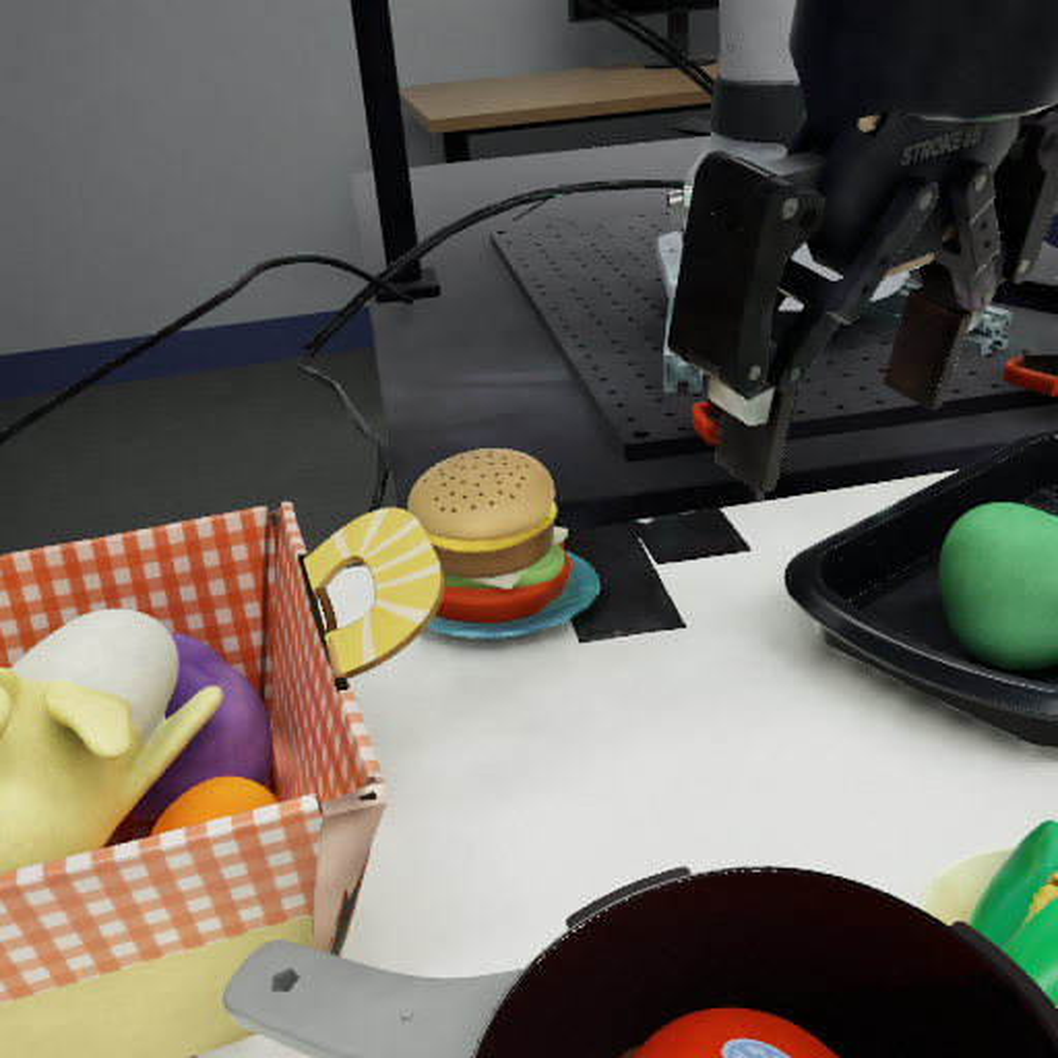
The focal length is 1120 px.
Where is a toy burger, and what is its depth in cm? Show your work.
Pixel: (478, 480)
Edge pixels: (409, 494), (553, 494)
Size in pixels = 553 − 409 = 144 px
True size ≈ 6.6 cm
Depth = focal length × true size / size in pixels = 1120 × 6.6 / 144 = 51.3 cm
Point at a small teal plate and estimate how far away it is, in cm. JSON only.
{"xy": [565, 606], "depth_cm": 51.9}
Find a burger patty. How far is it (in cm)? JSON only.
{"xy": [511, 554], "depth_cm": 49.9}
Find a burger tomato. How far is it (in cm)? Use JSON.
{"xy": [453, 598], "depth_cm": 50.6}
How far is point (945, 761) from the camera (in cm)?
41.3
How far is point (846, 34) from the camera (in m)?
0.277
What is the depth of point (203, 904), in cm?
28.0
